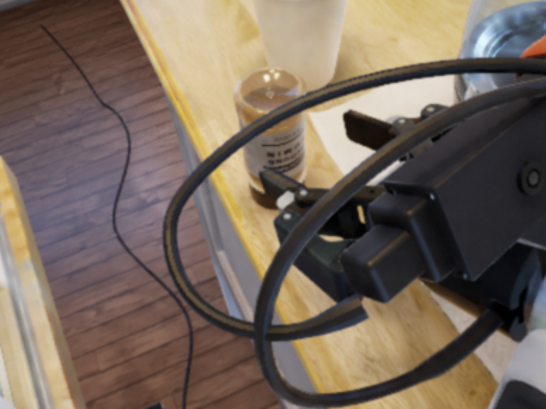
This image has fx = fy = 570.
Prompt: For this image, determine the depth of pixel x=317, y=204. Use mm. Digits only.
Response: 156

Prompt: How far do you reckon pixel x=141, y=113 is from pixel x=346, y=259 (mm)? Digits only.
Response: 1636

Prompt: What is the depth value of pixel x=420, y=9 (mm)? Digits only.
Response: 551

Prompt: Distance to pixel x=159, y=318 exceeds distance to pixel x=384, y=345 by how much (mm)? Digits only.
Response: 963

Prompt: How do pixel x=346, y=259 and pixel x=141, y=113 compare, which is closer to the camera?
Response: pixel x=346, y=259

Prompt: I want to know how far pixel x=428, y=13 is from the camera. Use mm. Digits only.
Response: 547

